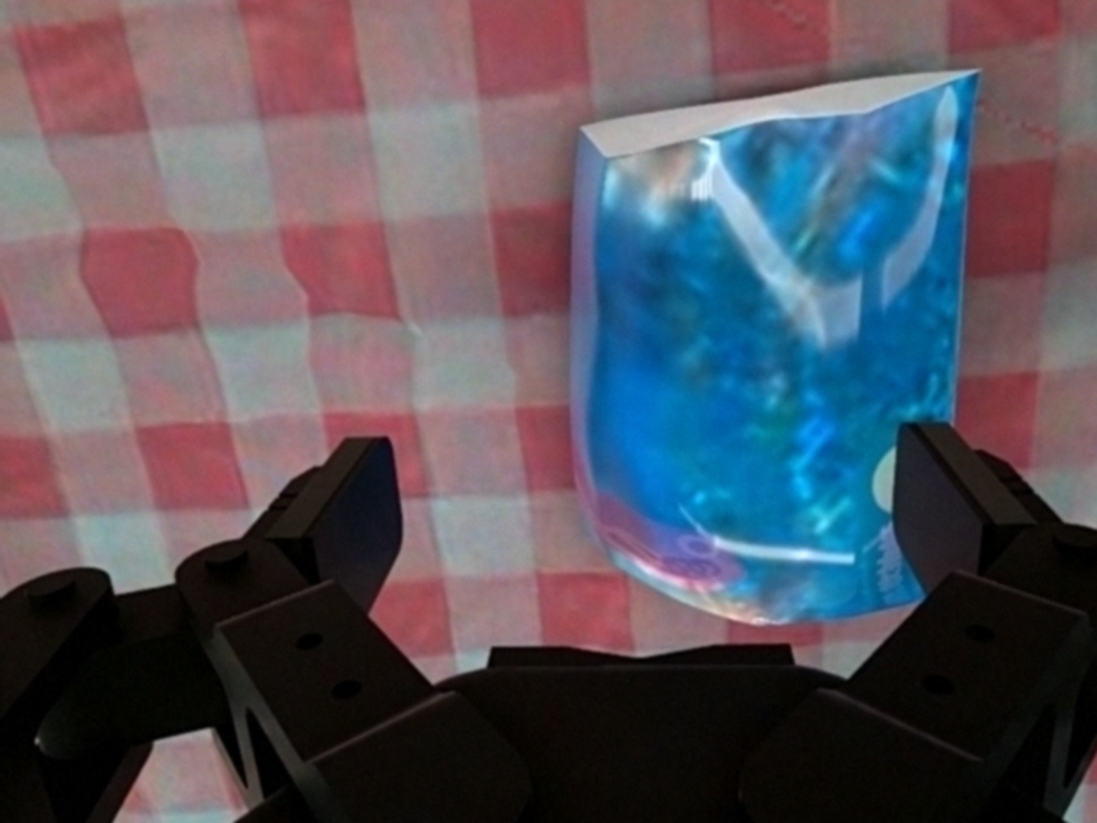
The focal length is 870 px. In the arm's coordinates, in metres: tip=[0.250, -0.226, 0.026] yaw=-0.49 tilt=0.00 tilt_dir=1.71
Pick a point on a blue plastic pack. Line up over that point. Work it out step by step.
Blue plastic pack: pixel (770, 385)
Spot straight below the gripper: (641, 359)
Gap right in the image: about 0.029 m
Gap up in the image: about -0.001 m
Image right, in the arm's axes = (cos(yaw), sin(yaw)) = (cos(-0.49), sin(-0.49)) = (0.882, -0.471)
Image up, in the arm's axes = (-sin(yaw), cos(yaw)) = (0.471, 0.882)
Move = gap right * image right + gap up * image up = 0.029 * (0.882, -0.471) + (-0.001) * (0.471, 0.882) = (0.025, -0.015) m
Goal = tip + move = (0.250, -0.226) + (0.025, -0.015) = (0.275, -0.241) m
Distance to move = sqrt(0.025^2 + (-0.015)^2) = 0.029 m
Already lined up (within 0.02 m)? 0.029 >= 0.02, so no
